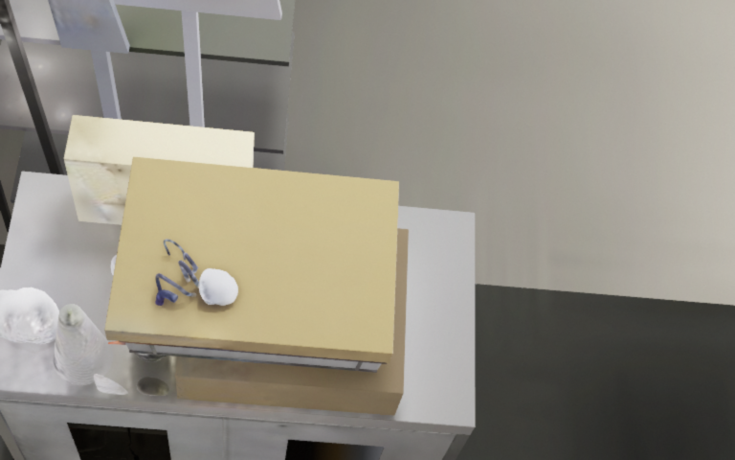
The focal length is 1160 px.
Is the white cone at (76,343) at less than 0.9 meters from the camera? Format: JSON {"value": false}
need distance pixel (61,373) to the white rounded blob at (210,288)
(Unit: meters) Format: JSON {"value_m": 0.39}
Estimate depth: the small white scrap at (106,382). (Unit: meters) Format: JSON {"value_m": 2.04}
Which is farther from the spot the photo was taken from, pixel (389,357) or pixel (244,446)? Format: JSON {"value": "pixel (244,446)"}
The white rounded blob at (210,288) is less than 4.6 meters from camera, true? Format: JSON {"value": true}
I want to know how far pixel (61,373) is from the camera. (Unit: meters) Format: JSON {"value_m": 2.09}
Pixel (241,289) is it farther from camera than pixel (58,424)? Format: JSON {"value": false}
What distance separates pixel (267,206) from the camera (meters)? Format: JSON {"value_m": 2.00}
